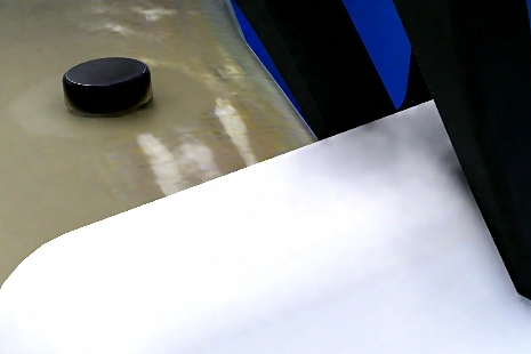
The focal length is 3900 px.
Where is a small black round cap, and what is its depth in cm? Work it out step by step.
Position in the image: (120, 80)
Edges: (62, 91), (150, 80)
Apparent size = √((150 - 62)² + (91 - 80)²) = 89 px
Physical size ≈ 1.5 cm
Distance = focal length · physical size / apparent size = 3900 · 1.5 / 89 = 65.7 cm
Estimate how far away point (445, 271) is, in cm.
47.6
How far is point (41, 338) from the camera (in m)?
0.451
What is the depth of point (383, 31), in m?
2.382
